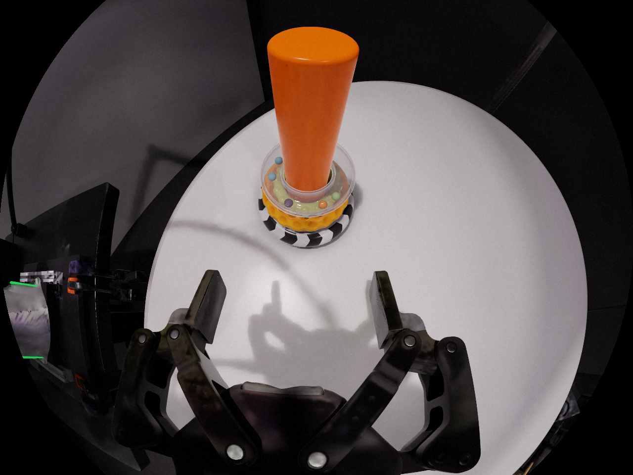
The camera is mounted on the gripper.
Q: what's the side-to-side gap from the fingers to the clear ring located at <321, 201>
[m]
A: Something like 0.016 m to the right.
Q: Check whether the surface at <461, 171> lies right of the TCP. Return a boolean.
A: true
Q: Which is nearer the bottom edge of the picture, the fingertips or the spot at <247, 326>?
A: The spot at <247, 326> is nearer the bottom of the picture than the fingertips.
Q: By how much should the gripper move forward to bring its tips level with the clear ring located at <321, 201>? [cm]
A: Close to 5.6 cm.
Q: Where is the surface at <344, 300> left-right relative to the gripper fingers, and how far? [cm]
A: 4.2 cm to the right or so.
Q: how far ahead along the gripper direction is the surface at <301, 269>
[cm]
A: 7.0 cm ahead.
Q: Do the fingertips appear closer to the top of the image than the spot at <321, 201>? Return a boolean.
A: False.
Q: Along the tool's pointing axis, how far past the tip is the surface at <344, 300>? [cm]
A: 4.4 cm in the pointing direction.
